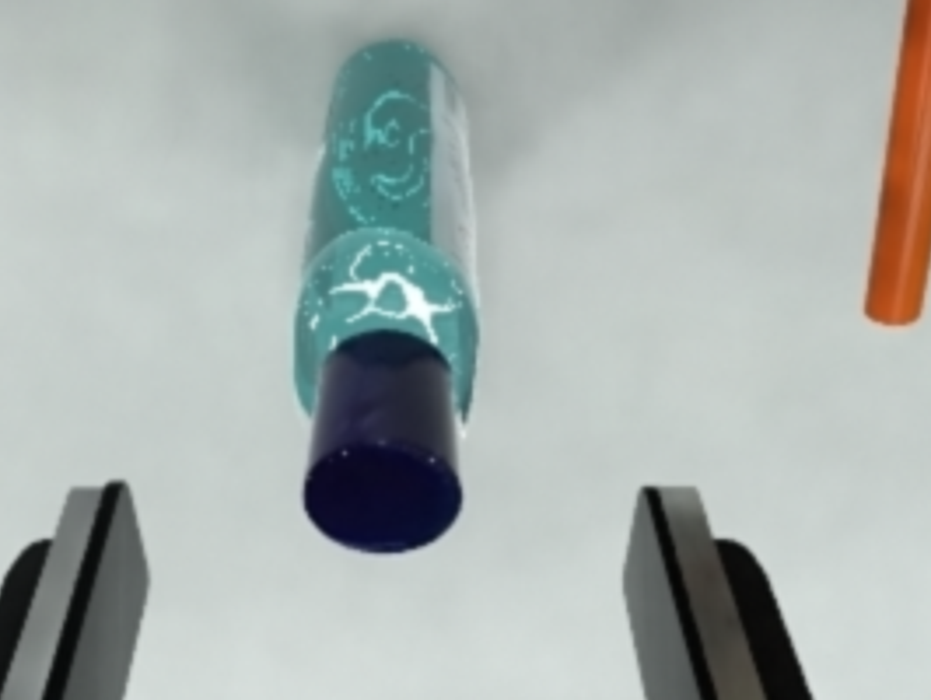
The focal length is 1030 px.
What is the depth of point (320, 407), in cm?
15.4
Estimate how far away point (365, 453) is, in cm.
14.1
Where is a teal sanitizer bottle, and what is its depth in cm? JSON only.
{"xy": [369, 222], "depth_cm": 16.0}
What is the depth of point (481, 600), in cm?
33.9
